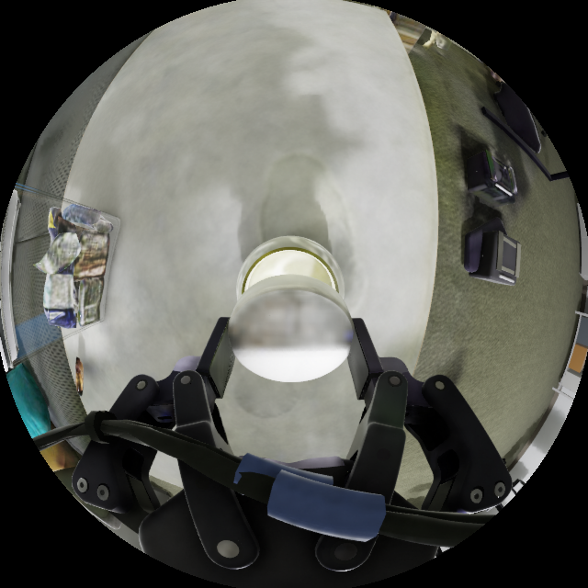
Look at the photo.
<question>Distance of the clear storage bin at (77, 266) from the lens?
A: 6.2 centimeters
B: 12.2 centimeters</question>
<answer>B: 12.2 centimeters</answer>
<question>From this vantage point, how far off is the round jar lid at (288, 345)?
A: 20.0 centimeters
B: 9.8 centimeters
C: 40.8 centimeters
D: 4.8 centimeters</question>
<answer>B: 9.8 centimeters</answer>
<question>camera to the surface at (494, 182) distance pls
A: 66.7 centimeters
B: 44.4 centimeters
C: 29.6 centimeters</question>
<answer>B: 44.4 centimeters</answer>
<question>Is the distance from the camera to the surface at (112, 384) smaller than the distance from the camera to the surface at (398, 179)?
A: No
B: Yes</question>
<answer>A: No</answer>
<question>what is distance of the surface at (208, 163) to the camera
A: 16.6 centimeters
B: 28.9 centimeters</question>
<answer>A: 16.6 centimeters</answer>
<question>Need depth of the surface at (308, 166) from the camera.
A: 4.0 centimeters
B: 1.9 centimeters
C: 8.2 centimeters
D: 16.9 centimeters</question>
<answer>D: 16.9 centimeters</answer>
